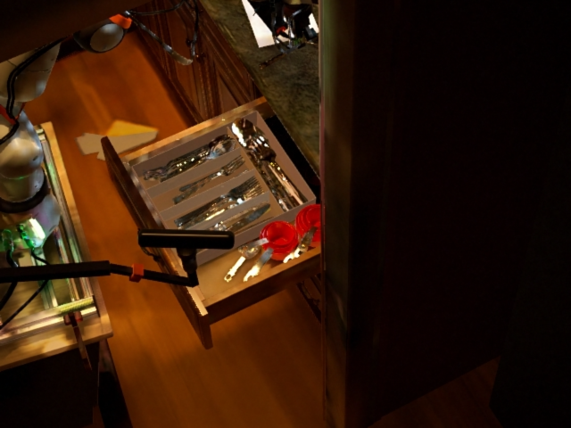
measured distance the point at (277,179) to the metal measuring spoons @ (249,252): 19 centimetres
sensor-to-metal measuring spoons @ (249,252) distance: 278 centimetres
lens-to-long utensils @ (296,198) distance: 284 centimetres
